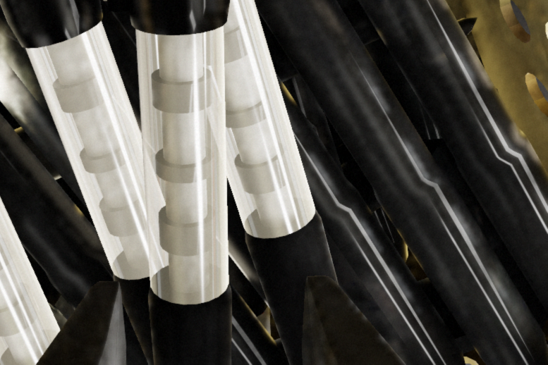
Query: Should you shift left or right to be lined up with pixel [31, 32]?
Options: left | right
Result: left
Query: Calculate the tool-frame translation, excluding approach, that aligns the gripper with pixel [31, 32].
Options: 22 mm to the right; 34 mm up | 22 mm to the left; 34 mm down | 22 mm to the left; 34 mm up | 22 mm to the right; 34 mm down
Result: 22 mm to the left; 34 mm up
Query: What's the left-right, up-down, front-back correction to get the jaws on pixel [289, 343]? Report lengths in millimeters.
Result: 11 mm to the right; 13 mm down; 7 mm forward
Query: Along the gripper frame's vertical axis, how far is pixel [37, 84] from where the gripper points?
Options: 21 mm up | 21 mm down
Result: 21 mm up
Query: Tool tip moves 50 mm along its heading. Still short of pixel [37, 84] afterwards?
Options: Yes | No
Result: No
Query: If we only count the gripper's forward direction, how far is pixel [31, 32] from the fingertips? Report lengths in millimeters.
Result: 13 mm
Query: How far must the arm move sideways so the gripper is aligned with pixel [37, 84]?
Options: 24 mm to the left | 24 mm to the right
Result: 24 mm to the left
